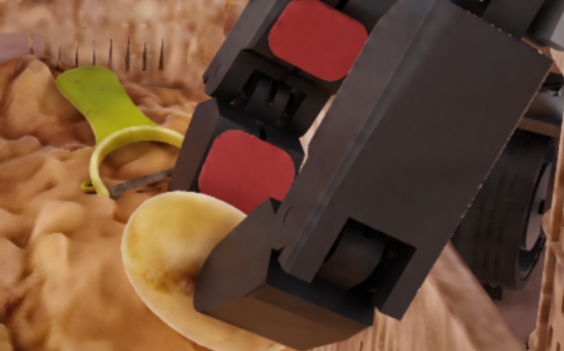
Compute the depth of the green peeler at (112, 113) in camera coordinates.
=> 699 millimetres
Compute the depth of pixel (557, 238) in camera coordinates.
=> 679 millimetres
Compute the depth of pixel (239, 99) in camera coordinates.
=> 498 millimetres
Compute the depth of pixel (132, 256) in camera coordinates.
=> 425 millimetres
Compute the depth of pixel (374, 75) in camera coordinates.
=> 350 millimetres
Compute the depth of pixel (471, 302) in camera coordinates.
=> 439 millimetres
